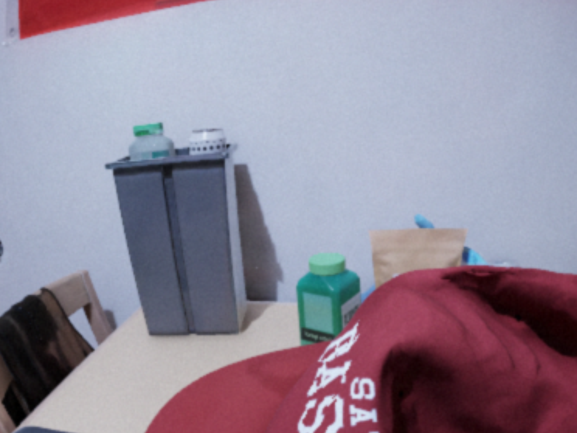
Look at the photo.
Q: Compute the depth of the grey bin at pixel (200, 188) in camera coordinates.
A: 810 millimeters
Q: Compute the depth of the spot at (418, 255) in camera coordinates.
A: 747 millimeters
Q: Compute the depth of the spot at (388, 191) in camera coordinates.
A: 928 millimeters
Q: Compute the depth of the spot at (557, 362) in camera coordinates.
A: 153 millimeters
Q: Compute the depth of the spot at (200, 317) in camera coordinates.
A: 881 millimeters
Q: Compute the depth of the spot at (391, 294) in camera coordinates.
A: 167 millimeters
